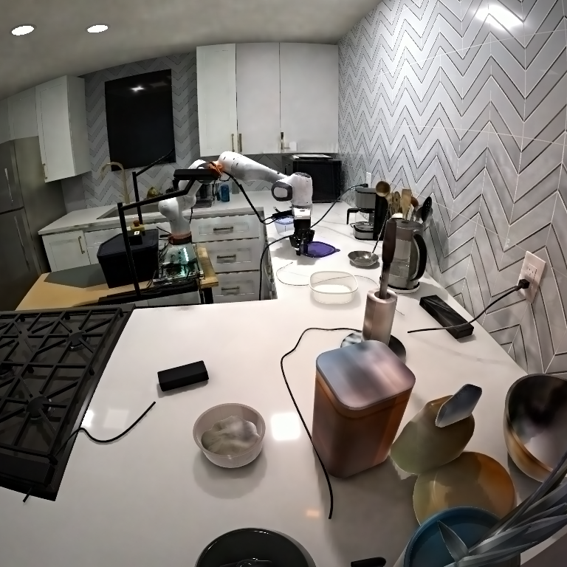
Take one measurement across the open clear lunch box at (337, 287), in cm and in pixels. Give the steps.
Physical size ≈ 16.3 cm
Edge pixels: (309, 287), (358, 287)
Size in pixels = 358 - 309 = 49 px
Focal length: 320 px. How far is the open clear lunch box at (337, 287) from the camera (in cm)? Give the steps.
Distance = focal length × physical size / size in pixels = 320 × 16.3 / 49 = 106.4 cm
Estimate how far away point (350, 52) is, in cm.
177.8
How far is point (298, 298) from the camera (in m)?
1.069
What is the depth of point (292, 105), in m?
2.206
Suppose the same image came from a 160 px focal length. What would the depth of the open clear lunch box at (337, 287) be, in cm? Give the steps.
Distance = focal length × physical size / size in pixels = 160 × 16.3 / 49 = 53.2 cm
